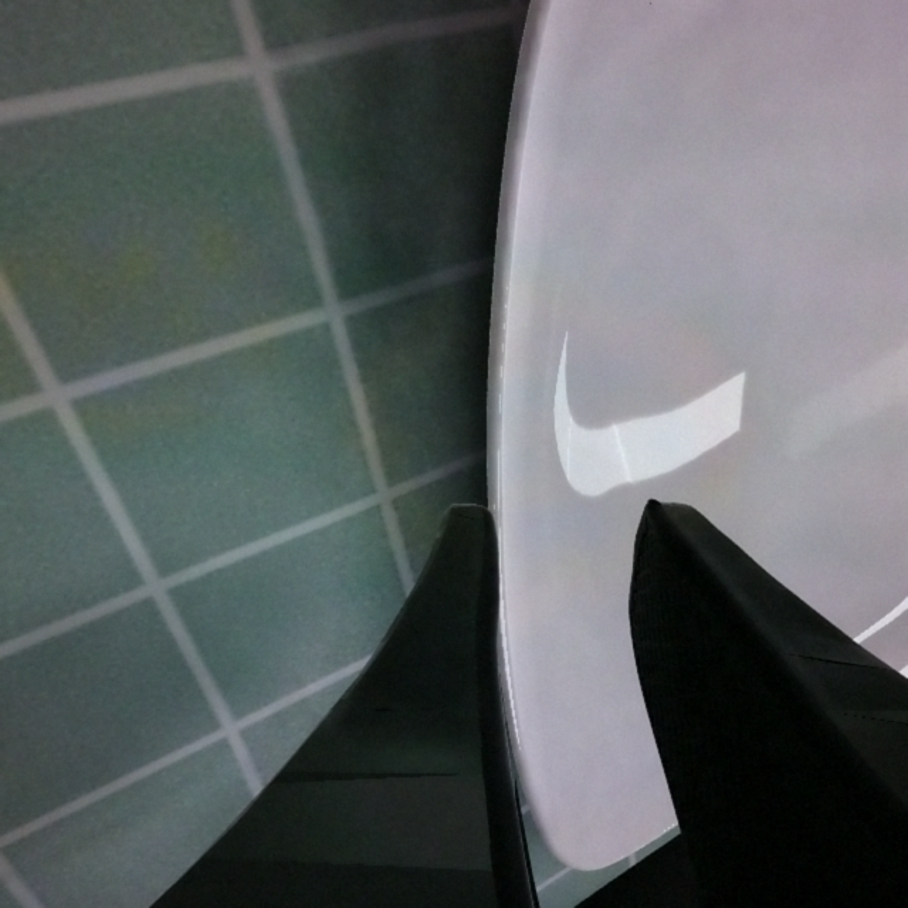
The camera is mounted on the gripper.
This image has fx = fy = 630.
Operator: How far is the surface at (758,534) from my fingertips (centimeters)? Just the number.
Robot: 11.4
Operator: Should the end effector go left or right so it's aligned with the surface at (745,426)?
Robot: right
Operator: The surface at (522,630) closer than 9 cm to the fingertips? Yes or no?
Robot: Yes
Operator: The surface at (745,426): how far in front of the fingers, along the direction the hand points (centimeters)? Just the number.
Robot: 7.2
